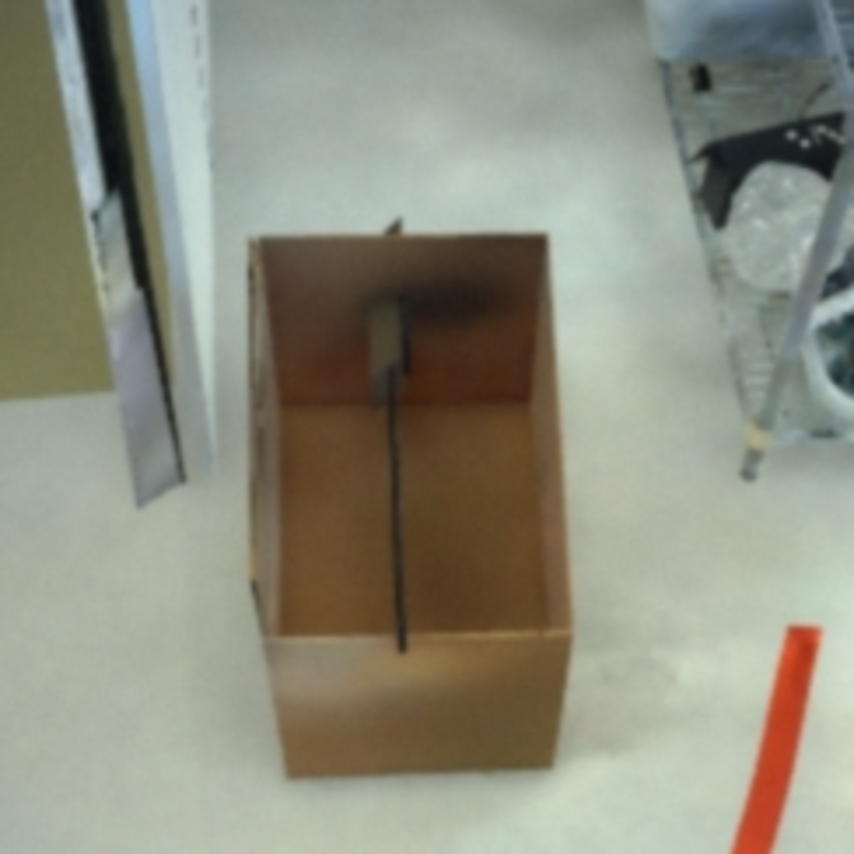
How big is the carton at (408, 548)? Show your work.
Real size ≈ 61.6 cm
Edge pixels: (392, 224), (420, 773)
Size in the image = sqrt((420 - 392)^2 + (773 - 224)^2) = 550 px
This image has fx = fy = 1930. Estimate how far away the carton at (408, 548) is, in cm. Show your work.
Depth = focal length * real size / size in the image = 1930 * 61.6 / 550 = 216.2 cm
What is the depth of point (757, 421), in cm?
231.3
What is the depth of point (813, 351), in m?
2.238
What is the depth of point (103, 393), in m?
2.435
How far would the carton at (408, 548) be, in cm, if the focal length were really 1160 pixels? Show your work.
Depth = focal length * real size / size in the image = 1160 * 61.6 / 550 = 129.9 cm
